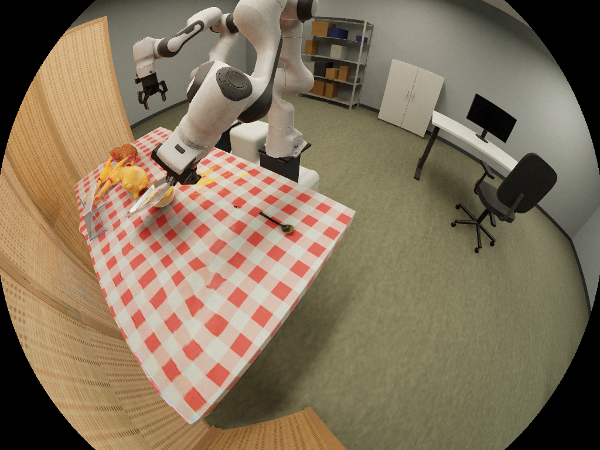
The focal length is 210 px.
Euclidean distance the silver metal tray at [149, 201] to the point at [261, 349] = 0.525 meters
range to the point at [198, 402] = 0.312 meters
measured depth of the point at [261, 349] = 0.452 meters
